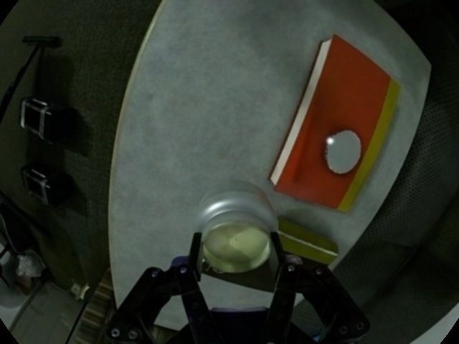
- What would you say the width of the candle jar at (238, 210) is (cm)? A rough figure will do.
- around 7 cm
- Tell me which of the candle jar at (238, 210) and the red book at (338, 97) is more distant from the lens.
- the red book
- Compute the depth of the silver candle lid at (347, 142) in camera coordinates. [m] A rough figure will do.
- around 0.22 m
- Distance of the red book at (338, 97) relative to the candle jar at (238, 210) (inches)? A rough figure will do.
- around 8 in
